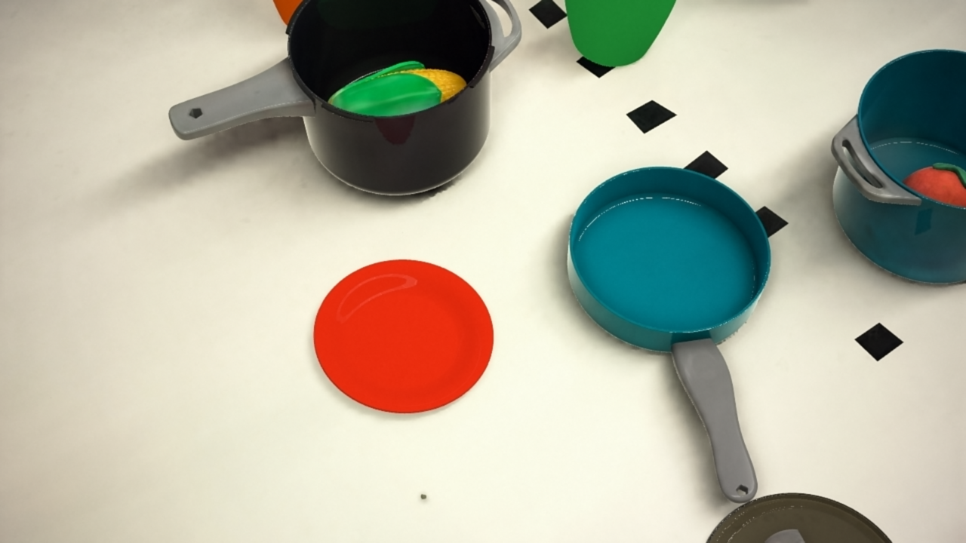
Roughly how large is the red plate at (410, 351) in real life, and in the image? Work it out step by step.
True size ≈ 9.8 cm
Edges: (313, 336), (493, 336)
Size in the image = 493 − 313 = 180 px
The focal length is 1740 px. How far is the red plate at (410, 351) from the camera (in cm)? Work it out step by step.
Depth = focal length × true size ÷ size in the image = 1740 × 9.8 ÷ 180 = 94.7 cm
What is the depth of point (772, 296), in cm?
98.8
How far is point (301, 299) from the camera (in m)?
0.967
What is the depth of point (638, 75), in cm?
107.3
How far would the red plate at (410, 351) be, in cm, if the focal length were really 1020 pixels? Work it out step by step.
Depth = focal length × true size ÷ size in the image = 1020 × 9.8 ÷ 180 = 55.5 cm
